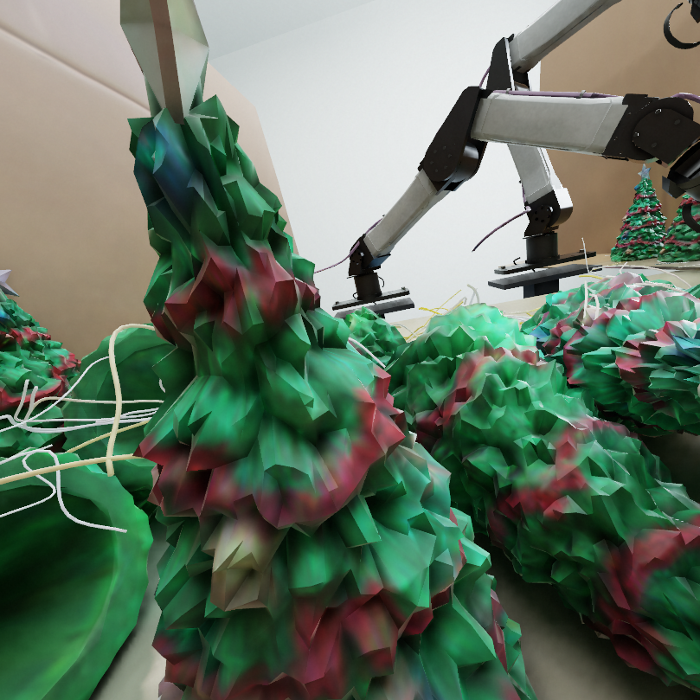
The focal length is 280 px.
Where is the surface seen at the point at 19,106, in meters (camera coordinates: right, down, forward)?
(-0.351, -0.257, 0.298)

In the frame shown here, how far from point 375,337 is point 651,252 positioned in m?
0.77

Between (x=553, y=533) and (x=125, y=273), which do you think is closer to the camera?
(x=553, y=533)

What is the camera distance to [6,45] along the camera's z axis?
0.969 feet

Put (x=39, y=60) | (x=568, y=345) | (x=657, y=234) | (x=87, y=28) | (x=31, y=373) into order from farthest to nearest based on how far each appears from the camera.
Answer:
(x=657, y=234)
(x=87, y=28)
(x=39, y=60)
(x=31, y=373)
(x=568, y=345)

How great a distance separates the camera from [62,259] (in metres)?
0.32

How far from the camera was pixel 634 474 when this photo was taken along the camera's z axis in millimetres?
89

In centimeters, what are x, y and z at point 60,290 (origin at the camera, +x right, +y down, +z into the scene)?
(-31.6, -6.5, 30.9)

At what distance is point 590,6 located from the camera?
18.42 inches

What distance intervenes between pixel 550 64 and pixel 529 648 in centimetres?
141.7

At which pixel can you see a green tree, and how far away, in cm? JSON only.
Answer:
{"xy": [698, 382], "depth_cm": 6.7}

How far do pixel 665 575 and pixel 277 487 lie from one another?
0.10 m

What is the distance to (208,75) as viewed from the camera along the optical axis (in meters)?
0.66

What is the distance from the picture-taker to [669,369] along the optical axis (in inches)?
3.03

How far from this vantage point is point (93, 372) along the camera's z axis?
0.525 ft

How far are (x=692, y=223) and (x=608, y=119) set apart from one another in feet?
0.52

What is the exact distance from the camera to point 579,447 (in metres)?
0.09

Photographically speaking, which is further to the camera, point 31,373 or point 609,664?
point 31,373
